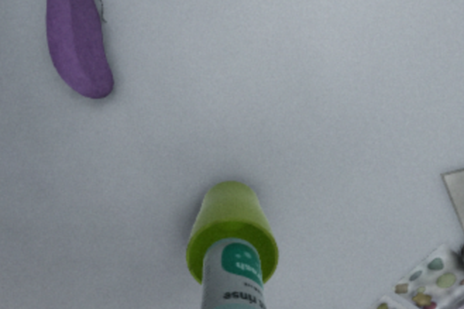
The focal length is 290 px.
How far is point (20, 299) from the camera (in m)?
0.353
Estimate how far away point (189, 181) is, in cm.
29.6
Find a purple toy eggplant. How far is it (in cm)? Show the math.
Position in the image: (71, 48)
Edges: (45, 21), (98, 13)
Span in pixels = sqrt((98 - 45)^2 + (21 - 13)^2) = 54 px
Physical span ≈ 4.0 cm
Depth = focal length * physical span / span in pixels = 290 * 4.0 / 54 = 21.5 cm
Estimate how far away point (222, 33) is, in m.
0.246
